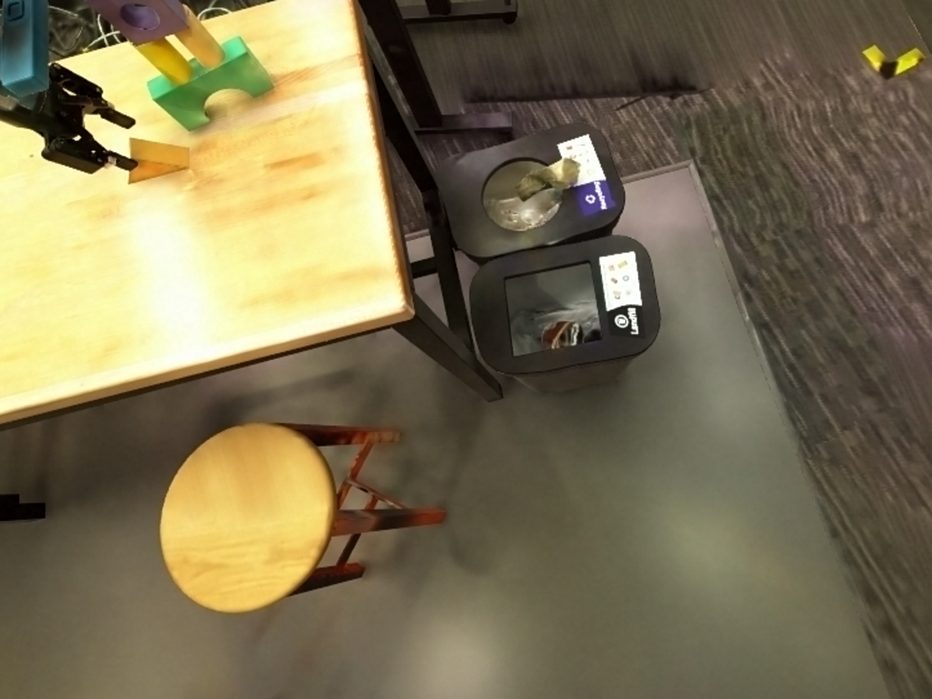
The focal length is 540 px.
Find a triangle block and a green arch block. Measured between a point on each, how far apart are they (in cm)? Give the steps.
Triangle block: at (160, 161), depth ≈ 80.0 cm
Green arch block: at (184, 98), depth ≈ 79.2 cm
Offset across the image ≈ 10.0 cm
Depth offset = 80.0 − 79.2 = 0.8 cm
Distance = √(offset across the image² + depth offset²) = √(10.0² + 0.8²) = 10.0 cm
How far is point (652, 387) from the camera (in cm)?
160.9
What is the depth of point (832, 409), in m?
1.548
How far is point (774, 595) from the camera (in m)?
1.434
